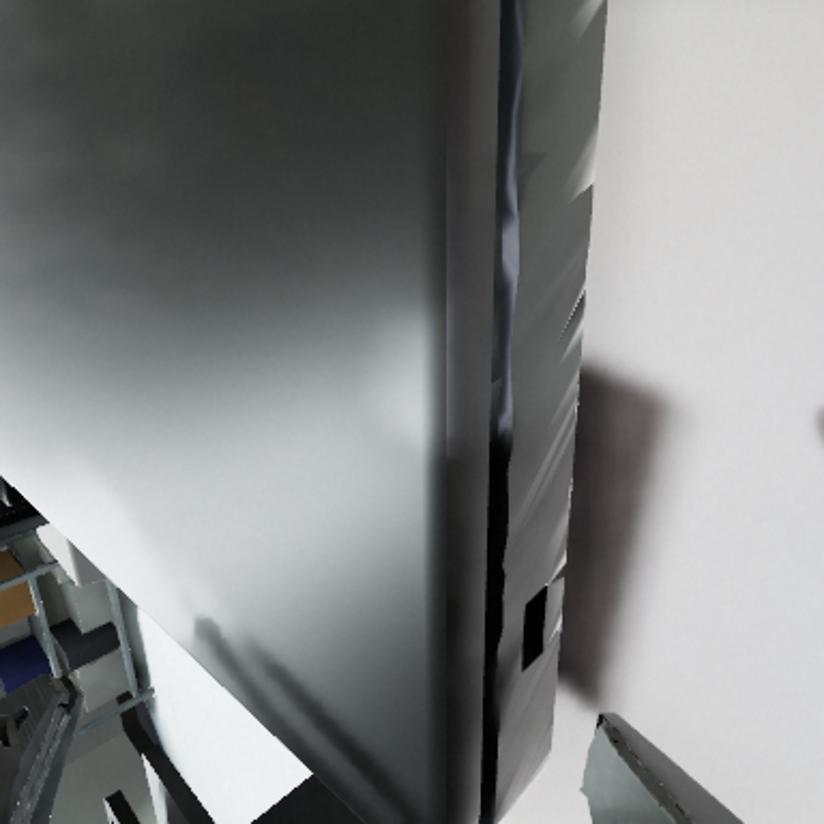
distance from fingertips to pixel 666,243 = 9.6 cm
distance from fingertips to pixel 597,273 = 9.1 cm
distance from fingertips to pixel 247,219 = 8.3 cm
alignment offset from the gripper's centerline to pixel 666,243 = 5.6 cm to the right, then 7.2 cm up
